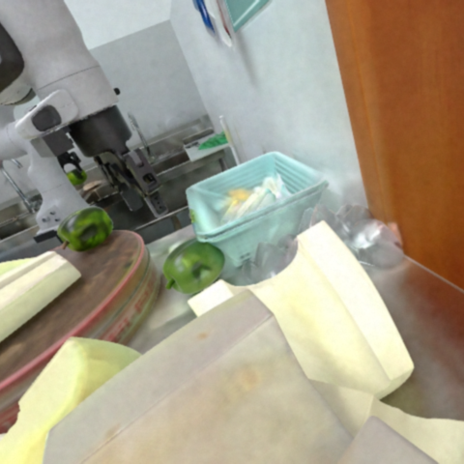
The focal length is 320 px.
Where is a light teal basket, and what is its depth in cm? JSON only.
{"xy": [217, 194], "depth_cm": 79.8}
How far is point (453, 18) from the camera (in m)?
0.386
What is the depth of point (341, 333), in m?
0.320
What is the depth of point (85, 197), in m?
1.829
